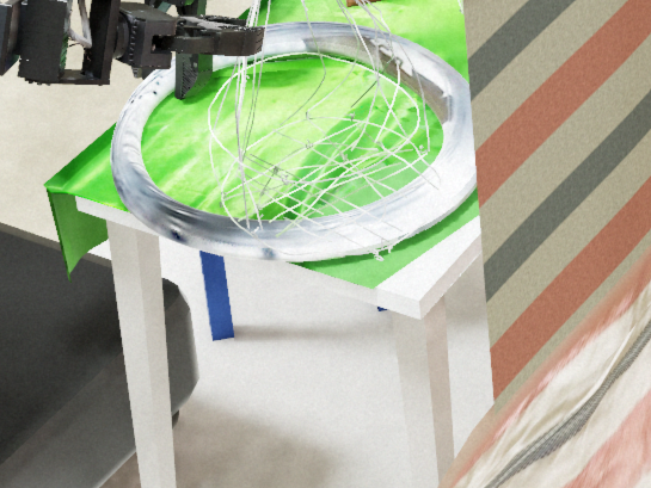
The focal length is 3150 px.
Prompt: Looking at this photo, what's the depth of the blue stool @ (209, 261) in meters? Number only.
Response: 4.21

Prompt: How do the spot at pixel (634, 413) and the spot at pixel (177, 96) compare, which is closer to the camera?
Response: spot at pixel (634, 413)

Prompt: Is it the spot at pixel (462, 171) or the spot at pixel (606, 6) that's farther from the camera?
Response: spot at pixel (462, 171)

